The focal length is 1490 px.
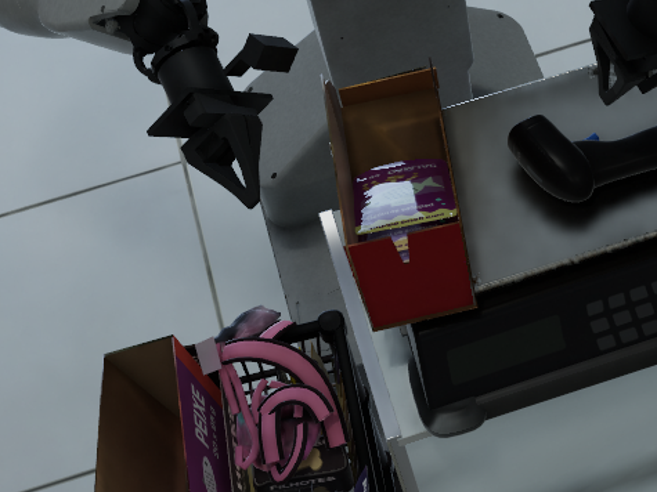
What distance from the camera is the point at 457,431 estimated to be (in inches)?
56.66

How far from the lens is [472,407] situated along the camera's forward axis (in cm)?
144.0

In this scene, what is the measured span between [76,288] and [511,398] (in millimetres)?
1416

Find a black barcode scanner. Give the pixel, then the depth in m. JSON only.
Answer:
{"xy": [636, 155], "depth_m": 1.417}

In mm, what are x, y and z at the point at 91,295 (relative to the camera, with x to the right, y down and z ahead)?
(-420, 86, 2698)

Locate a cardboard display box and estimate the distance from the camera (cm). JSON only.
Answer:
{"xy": [378, 109], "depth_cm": 154.5}

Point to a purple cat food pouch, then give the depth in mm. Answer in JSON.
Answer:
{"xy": [396, 199], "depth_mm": 1413}

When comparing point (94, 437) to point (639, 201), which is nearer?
point (639, 201)

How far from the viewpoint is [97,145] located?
9.448 ft

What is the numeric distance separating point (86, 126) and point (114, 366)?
44.31 inches

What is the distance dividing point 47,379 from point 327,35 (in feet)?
3.519

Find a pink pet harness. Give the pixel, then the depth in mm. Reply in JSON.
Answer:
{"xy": [304, 408], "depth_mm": 1835}

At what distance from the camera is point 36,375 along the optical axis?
2.629m

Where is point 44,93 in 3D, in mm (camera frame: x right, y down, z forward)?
(-559, -303, 2974)

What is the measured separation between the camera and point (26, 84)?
2.994 m

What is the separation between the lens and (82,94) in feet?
9.698

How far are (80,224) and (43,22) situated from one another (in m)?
1.337

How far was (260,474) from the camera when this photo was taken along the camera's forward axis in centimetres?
182.5

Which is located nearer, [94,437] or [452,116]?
[452,116]

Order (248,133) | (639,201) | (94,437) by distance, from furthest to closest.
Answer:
(94,437), (639,201), (248,133)

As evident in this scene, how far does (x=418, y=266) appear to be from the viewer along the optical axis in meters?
1.330
